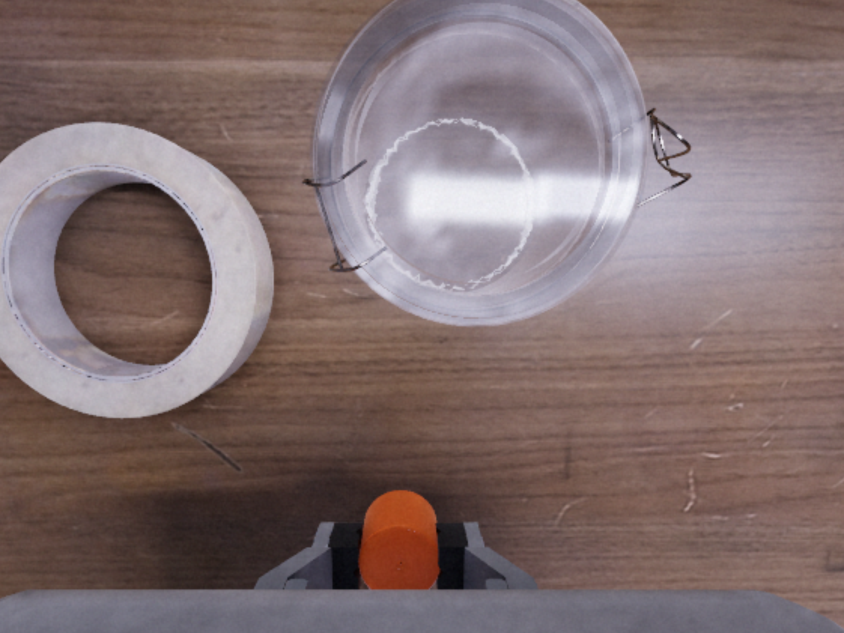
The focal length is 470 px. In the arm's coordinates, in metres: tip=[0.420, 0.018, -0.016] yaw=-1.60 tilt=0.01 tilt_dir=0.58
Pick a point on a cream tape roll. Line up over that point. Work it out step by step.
Cream tape roll: pixel (27, 289)
Where the gripper would land: (402, 475)
Error right in the image ≈ -0.153 m
Error up in the image ≈ 0.087 m
Image right, in the arm's axes = (cos(yaw), sin(yaw)) = (cos(-1.60), sin(-1.60)) = (-0.029, -1.000)
Image up, in the arm's axes = (-sin(yaw), cos(yaw)) = (1.000, -0.029)
Move = error right * image right + error up * image up = -0.153 * (-0.029, -1.000) + 0.087 * (1.000, -0.029) = (0.091, 0.150) m
Target = tip + move = (0.420, 0.018) + (0.091, 0.150) = (0.511, 0.168) m
Length of the move = sqrt(0.091^2 + 0.150^2) = 0.175 m
Lined up to begin with (within 0.02 m)? 0.175 >= 0.02, so no
